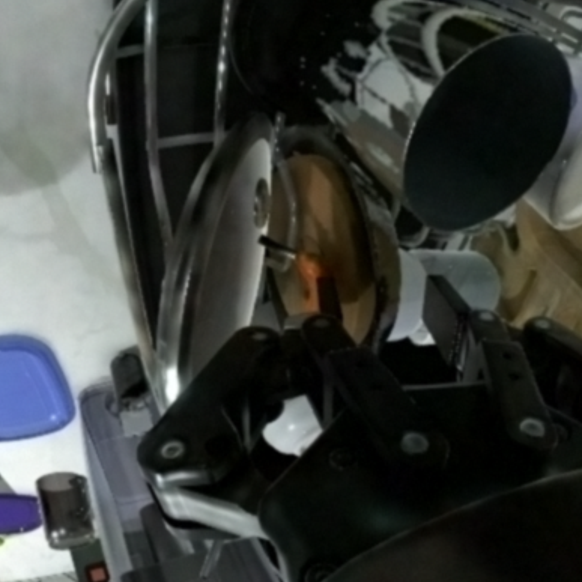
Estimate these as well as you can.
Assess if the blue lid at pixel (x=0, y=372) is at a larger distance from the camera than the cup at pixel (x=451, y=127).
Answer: yes
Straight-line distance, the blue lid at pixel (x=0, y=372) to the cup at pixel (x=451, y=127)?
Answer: ~37.0 centimetres
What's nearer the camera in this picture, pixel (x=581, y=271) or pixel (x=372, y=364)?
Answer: pixel (x=372, y=364)
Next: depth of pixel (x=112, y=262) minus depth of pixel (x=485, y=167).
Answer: ~13.9 centimetres
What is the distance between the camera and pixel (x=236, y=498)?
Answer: ~7.3 centimetres
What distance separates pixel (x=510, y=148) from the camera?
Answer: ~13.2 centimetres
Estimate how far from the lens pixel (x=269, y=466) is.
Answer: ~28.6 centimetres
